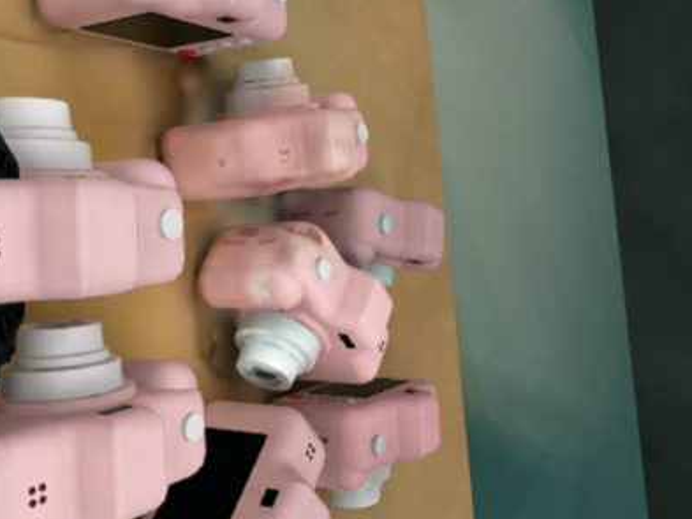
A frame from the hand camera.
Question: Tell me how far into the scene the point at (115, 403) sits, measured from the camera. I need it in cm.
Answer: Close to 23.7 centimeters.

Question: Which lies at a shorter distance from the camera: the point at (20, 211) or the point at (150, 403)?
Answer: The nearer one is the point at (20, 211).

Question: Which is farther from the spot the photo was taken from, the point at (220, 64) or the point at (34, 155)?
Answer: the point at (220, 64)

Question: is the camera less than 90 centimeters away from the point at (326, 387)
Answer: Yes.

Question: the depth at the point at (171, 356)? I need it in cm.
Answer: About 32.7 centimeters.

